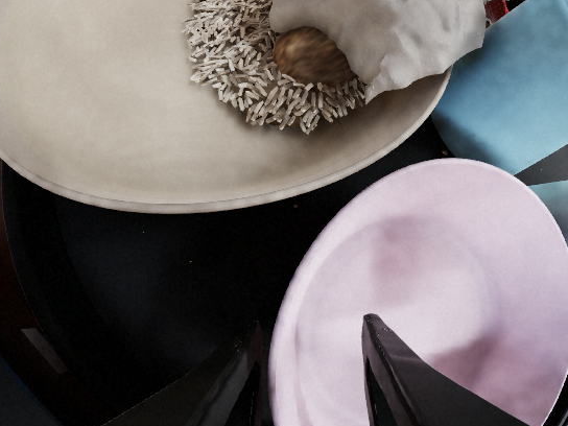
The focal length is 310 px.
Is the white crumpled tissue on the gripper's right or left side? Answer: right
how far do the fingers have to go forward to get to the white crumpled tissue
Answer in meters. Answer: 0.029
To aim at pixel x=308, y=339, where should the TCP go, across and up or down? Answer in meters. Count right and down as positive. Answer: (-0.001, 0.017)
